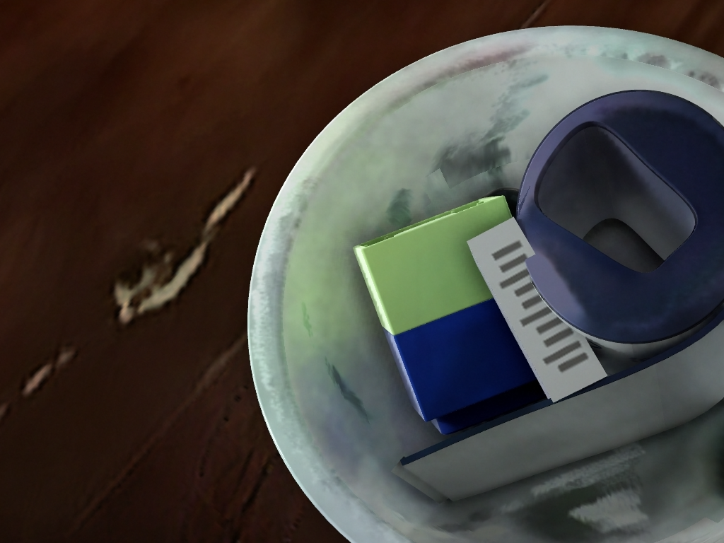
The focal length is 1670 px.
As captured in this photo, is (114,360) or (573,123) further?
(114,360)

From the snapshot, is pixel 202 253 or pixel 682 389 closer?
pixel 682 389

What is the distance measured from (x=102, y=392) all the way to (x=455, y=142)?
0.101m

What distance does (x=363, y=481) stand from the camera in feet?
1.136

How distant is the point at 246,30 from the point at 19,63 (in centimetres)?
6.0

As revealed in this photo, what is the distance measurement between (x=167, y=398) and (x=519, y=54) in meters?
0.113

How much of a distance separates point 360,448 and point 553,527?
0.147ft

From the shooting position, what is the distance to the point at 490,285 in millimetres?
332

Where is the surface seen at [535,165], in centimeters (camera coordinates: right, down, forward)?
(3.5, -2.2, 33.9)

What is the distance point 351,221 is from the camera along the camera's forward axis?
1.237 ft

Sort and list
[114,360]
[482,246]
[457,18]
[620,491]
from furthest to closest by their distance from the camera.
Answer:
[457,18]
[114,360]
[620,491]
[482,246]

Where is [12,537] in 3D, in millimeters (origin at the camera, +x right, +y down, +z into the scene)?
(-79, 60, 380)

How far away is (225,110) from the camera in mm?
422

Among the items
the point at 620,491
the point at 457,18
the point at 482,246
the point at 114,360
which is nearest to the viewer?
the point at 482,246

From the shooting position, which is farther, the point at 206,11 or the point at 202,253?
the point at 206,11

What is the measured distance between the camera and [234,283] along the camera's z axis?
40.1 cm

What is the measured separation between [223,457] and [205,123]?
3.52 inches

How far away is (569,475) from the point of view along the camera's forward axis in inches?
14.42

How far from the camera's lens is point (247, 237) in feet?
1.331

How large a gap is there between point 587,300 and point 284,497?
0.090 meters

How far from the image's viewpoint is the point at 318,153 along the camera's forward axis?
37.1 cm

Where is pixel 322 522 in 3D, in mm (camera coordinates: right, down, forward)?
(-9, 56, 372)

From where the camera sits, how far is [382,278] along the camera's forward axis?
0.345m
